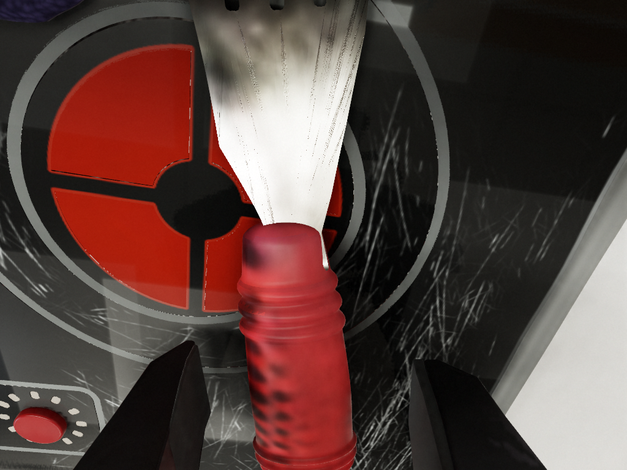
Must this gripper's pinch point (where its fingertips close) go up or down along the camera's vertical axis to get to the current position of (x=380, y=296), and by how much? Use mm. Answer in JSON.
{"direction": "up", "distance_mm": 19}

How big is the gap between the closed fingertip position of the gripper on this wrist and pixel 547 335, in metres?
0.05

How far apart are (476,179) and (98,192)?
0.07 metres

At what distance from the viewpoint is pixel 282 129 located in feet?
0.21

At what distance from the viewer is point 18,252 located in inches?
3.07

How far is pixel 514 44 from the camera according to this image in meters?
0.06

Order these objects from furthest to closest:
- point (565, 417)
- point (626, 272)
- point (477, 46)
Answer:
point (565, 417), point (626, 272), point (477, 46)

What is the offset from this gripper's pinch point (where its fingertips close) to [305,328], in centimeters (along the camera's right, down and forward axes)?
(-0.1, -1.5, -1.9)

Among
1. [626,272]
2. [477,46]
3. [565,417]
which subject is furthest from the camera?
[565,417]

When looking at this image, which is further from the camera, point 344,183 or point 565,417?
point 565,417

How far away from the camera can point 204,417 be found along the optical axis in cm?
8.9

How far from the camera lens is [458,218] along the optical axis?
0.247 ft

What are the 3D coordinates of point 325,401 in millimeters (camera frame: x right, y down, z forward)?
(2, 32, 77)

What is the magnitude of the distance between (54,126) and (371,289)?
0.211 ft

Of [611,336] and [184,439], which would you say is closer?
[184,439]

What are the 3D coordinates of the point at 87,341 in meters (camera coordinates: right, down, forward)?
(-0.051, 0.024, 0.090)

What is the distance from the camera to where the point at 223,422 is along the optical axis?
10.5cm

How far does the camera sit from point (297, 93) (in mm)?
62

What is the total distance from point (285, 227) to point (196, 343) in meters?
0.04

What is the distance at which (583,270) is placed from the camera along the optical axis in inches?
3.20

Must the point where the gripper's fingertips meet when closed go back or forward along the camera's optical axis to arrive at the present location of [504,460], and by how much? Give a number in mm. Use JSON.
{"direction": "back", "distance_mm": 27}

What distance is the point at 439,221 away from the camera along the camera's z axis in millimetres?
75

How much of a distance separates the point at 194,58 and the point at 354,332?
63 millimetres

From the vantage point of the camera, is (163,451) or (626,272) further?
(626,272)

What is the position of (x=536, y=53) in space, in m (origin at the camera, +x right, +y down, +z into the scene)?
(0.034, -0.028, 0.061)

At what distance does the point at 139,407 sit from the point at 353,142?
0.06 meters

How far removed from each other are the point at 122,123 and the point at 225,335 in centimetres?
4.9
